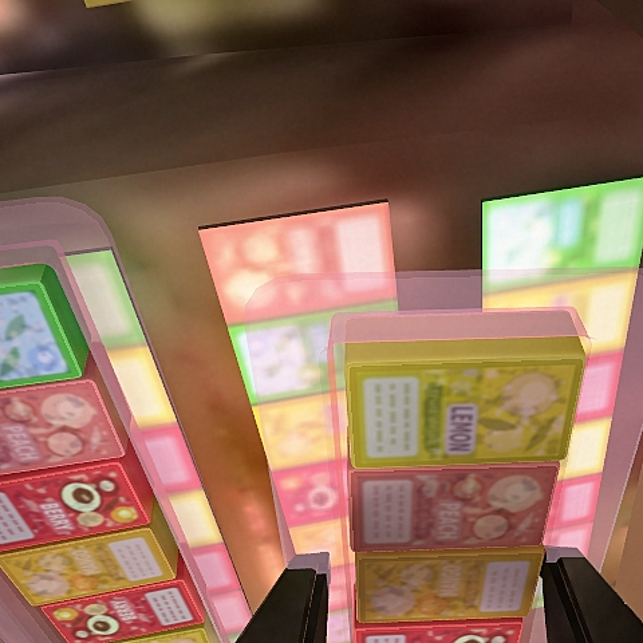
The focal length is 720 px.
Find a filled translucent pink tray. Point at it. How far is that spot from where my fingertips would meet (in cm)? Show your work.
Where the fingertips would meet: pixel (443, 555), depth ≈ 10.2 cm
Filled translucent pink tray: pixel (411, 381), depth ≈ 7.4 cm
Ahead = object depth - fingertip depth = 7.4 - 10.2 = -2.8 cm
Right of the fingertips ≈ -0.4 cm
Down from the fingertips ≈ -2.7 cm
Straight-line distance = √(ahead² + right² + down²) = √((-2.8)² + (-0.4)² + (-2.7)²) = 3.9 cm
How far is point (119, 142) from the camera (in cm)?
9.5
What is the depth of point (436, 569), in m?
0.095
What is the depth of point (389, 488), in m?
0.085
